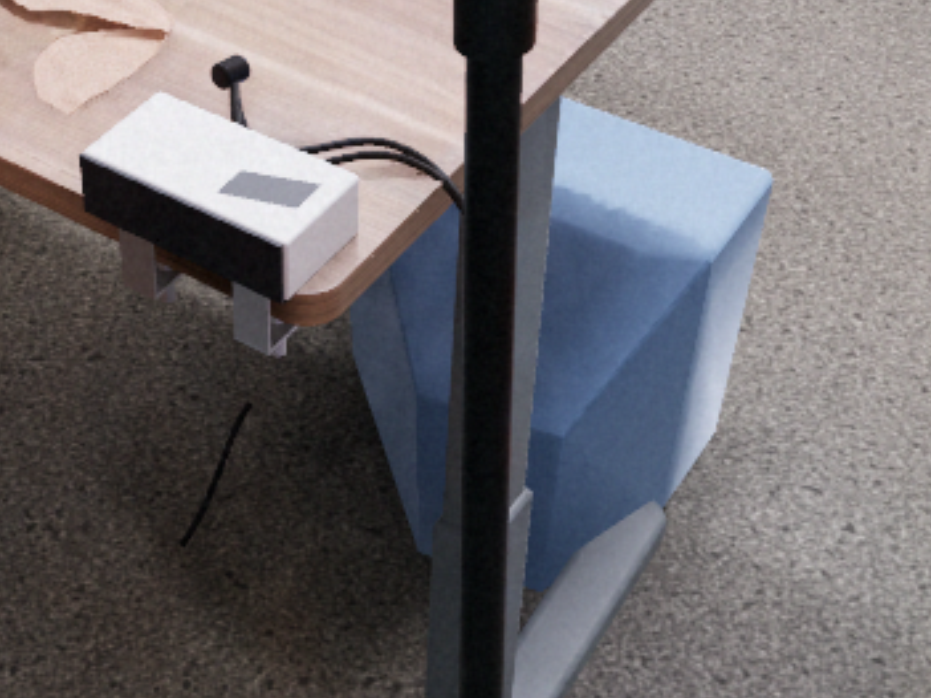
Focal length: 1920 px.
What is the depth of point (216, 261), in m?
1.053
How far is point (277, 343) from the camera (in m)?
1.088
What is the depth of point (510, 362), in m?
0.870
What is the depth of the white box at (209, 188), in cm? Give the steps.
True size ≈ 14.9 cm
Endpoints: (100, 137), (339, 249)
Size in pixels = √((339 − 100)² + (249 − 137)²) = 264 px
Distance from the camera = focal length × true size / size in pixels = 1920 × 14.9 / 264 = 108.4 cm
